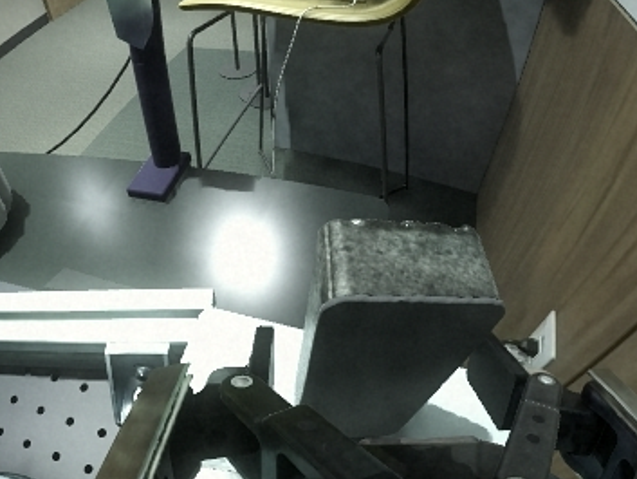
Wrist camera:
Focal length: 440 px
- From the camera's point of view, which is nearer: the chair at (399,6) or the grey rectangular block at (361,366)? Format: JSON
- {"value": "grey rectangular block"}
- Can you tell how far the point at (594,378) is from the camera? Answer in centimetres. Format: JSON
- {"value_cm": 11.2}
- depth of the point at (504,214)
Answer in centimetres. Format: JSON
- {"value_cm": 107.2}
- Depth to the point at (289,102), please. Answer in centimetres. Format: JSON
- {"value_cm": 143.3}
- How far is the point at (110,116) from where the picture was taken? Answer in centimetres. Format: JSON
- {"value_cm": 175.7}
